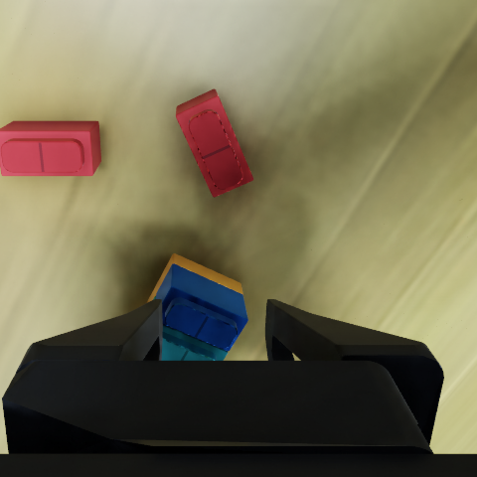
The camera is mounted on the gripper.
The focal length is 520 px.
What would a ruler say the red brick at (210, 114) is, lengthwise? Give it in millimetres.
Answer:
34
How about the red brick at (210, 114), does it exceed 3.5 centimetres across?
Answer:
No.
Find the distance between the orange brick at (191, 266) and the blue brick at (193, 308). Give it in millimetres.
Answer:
27
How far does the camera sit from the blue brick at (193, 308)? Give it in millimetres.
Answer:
184
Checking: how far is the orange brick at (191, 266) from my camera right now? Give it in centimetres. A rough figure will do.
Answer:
21
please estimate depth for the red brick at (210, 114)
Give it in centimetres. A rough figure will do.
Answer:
17
